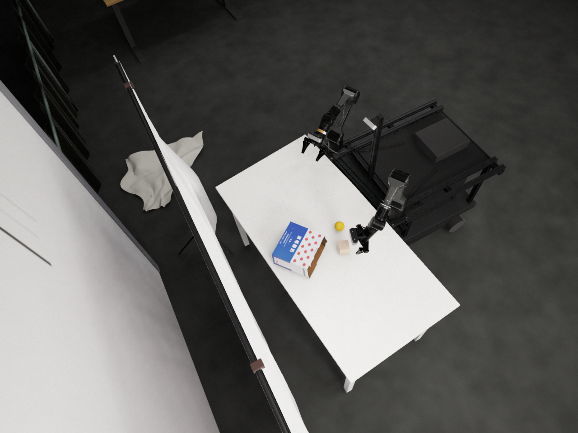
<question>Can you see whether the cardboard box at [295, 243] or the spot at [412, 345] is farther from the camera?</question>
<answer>Depth comparison of the cardboard box at [295, 243] and the spot at [412, 345]: the farther is the spot at [412, 345].</answer>
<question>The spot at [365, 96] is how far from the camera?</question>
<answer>The camera is separated from the spot at [365, 96] by 3.98 metres.</answer>
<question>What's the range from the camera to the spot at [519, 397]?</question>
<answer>The camera is separated from the spot at [519, 397] by 2.56 metres.</answer>
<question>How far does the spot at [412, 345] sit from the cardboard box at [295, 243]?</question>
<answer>A string stretched from the cardboard box at [295, 243] to the spot at [412, 345] would measure 1.20 metres.</answer>
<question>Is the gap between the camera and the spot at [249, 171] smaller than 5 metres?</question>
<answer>Yes.</answer>
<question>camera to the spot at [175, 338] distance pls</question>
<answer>The spot at [175, 338] appears at a camera distance of 2.62 metres.</answer>
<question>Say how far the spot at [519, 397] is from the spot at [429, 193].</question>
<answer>The direct distance between the spot at [519, 397] and the spot at [429, 193] works out to 1.40 metres.</answer>
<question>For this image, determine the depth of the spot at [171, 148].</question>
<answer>The distance from the camera to the spot at [171, 148] comes out to 3.81 metres.</answer>
